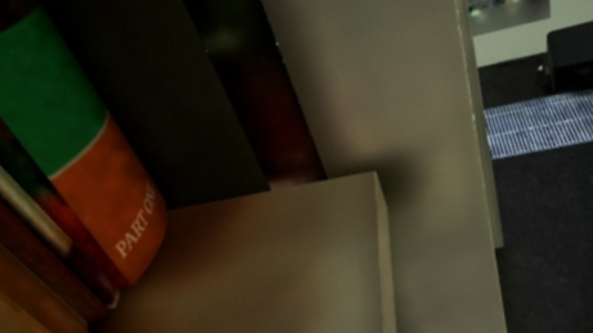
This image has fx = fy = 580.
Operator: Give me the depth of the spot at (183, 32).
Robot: 211 mm
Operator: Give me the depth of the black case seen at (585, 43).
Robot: 2184 mm
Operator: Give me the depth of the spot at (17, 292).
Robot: 184 mm
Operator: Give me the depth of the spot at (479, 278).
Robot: 288 mm
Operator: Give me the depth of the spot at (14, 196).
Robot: 183 mm
